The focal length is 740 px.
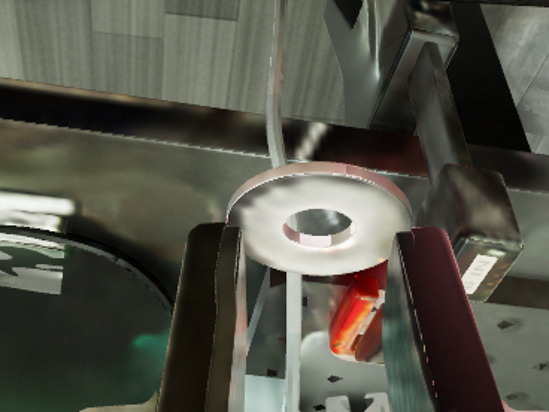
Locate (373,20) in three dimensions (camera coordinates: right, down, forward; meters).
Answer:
(0.040, -0.075, 0.291)

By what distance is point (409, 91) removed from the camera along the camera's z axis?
0.848 feet

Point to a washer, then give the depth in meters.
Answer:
[367, 232], 0.091 meters

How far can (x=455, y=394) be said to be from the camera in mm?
71

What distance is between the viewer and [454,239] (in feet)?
0.624

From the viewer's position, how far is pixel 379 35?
0.280m

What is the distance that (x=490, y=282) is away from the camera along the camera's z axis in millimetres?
199

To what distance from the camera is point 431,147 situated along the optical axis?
0.231 m

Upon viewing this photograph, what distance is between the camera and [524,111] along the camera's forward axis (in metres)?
1.413

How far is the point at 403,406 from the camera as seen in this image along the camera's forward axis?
0.088m
